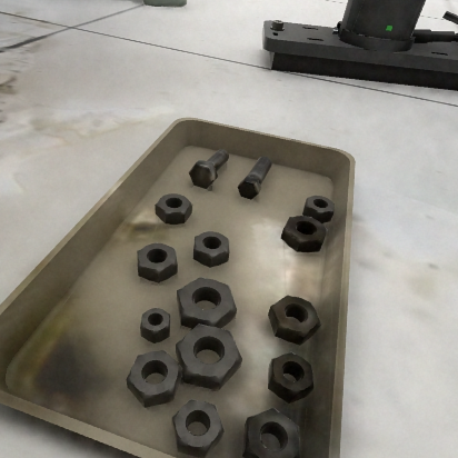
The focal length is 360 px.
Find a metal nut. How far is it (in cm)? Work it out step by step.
Location: (272, 420)
Endpoints: (243, 442), (300, 442)
Size in pixels = 300 − 243 = 57 px
Actual size ≈ 1.4 cm
Distance = focal length × actual size / size in pixels = 360 × 1.4 / 57 = 8.8 cm
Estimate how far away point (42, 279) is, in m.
0.12
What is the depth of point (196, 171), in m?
0.18
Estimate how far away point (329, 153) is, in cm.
19.4
